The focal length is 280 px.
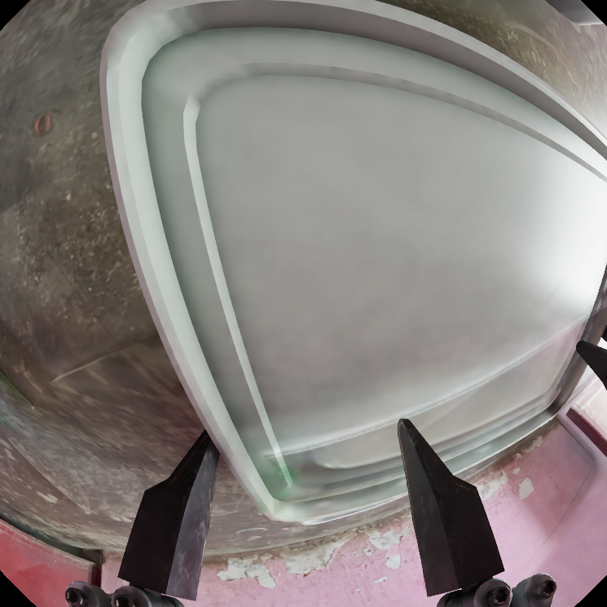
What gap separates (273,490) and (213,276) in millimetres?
105

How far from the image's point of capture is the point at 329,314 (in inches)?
2.95

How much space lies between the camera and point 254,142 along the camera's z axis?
2.03 inches

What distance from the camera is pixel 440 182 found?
0.210 feet

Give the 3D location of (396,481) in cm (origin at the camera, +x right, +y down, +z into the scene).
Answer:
(5.3, 10.2, 13.3)

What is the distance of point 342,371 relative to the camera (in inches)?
3.38

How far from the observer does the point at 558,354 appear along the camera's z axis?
13.3cm

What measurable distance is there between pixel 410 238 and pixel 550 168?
0.074m

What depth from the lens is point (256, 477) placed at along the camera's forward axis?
9.5 centimetres

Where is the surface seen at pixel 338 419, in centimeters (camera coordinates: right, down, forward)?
(1.3, 4.3, 9.7)

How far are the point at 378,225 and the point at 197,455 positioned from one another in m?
0.079

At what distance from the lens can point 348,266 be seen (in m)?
0.070

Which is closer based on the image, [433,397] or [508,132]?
[508,132]

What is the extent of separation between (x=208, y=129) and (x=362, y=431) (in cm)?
11.4

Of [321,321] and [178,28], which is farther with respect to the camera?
[321,321]

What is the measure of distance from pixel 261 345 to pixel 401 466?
0.386ft

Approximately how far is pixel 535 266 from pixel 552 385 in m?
0.152

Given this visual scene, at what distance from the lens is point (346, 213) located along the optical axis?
0.208 ft

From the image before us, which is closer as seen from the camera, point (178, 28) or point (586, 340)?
point (178, 28)

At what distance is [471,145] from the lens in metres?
0.060

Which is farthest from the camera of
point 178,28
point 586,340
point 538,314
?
point 586,340

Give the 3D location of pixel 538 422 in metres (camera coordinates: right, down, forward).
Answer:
(0.196, 0.100, 0.161)

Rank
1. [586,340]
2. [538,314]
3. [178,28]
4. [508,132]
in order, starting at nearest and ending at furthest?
[178,28], [508,132], [538,314], [586,340]
